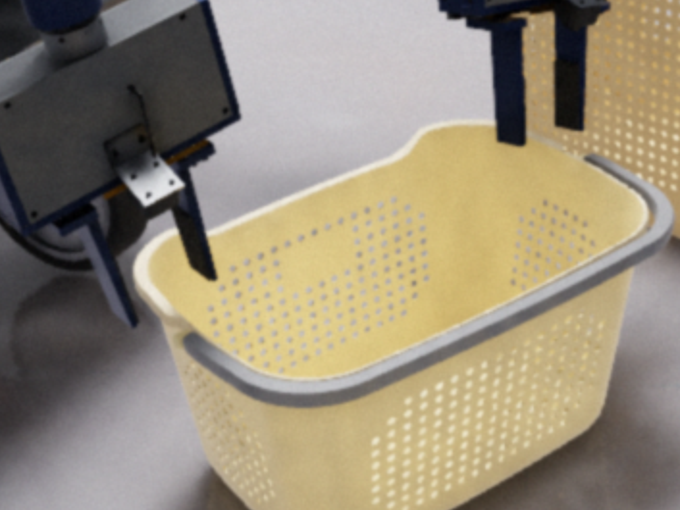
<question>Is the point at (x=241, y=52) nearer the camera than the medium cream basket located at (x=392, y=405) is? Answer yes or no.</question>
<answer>no</answer>
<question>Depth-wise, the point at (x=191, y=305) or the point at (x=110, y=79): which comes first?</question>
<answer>the point at (x=110, y=79)</answer>
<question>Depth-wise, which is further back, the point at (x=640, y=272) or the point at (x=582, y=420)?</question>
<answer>the point at (x=640, y=272)</answer>
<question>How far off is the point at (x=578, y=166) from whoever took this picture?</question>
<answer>107.0 cm</answer>
